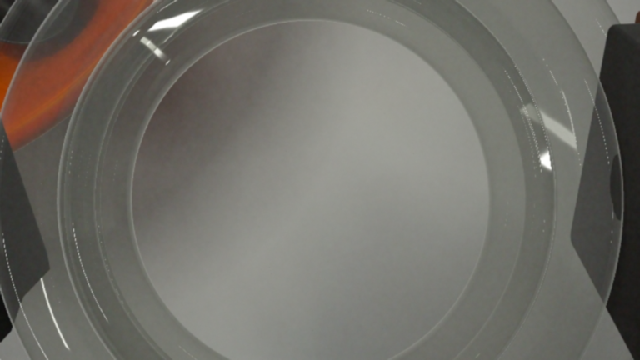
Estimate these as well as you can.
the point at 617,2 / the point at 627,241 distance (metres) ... 0.20
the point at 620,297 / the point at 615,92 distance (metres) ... 0.02
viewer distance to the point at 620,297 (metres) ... 0.06
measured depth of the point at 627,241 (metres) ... 0.06
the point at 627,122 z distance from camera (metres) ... 0.06
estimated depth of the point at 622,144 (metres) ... 0.06
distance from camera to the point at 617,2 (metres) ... 0.23
